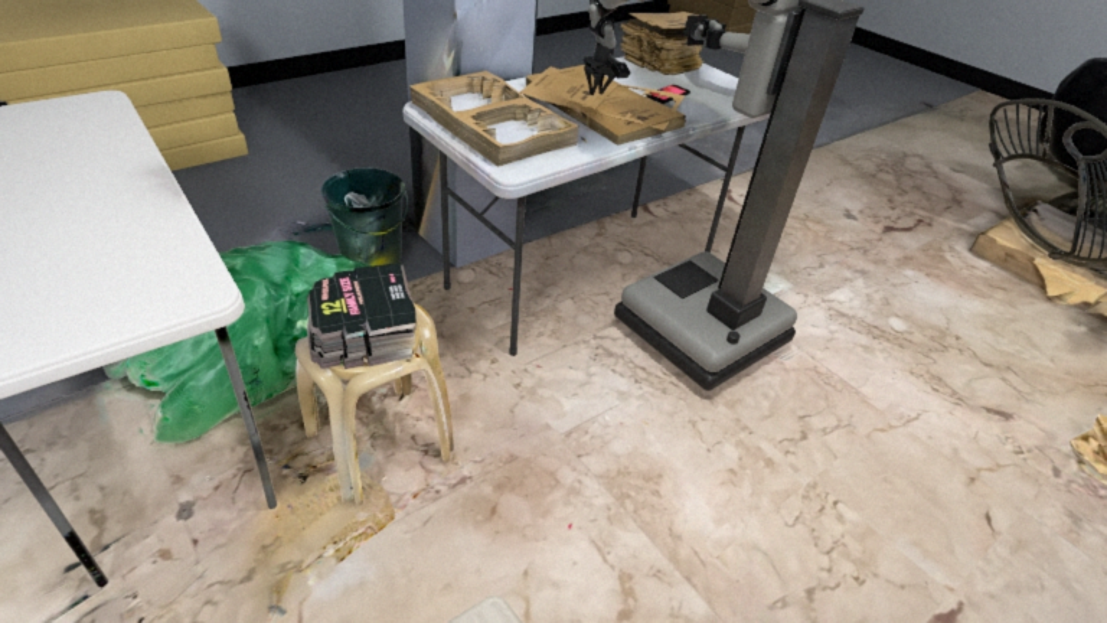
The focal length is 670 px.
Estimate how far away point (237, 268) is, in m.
2.241
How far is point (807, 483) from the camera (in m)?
2.049
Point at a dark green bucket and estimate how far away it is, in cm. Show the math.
Position in the image: (368, 245)
Edges: (330, 216), (405, 216)
Span in pixels = 405 − 330 = 75 px
Real span ≈ 28.0 cm
Depth = focal length × real span ÷ span in pixels = 670 × 28.0 ÷ 75 = 250.1 cm
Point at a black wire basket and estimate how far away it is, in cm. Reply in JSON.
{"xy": [1084, 124], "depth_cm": 255.0}
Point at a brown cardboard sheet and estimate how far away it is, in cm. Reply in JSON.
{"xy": [549, 82], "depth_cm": 228.3}
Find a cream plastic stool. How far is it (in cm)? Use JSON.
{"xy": [431, 364], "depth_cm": 180.3}
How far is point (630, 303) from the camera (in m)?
2.415
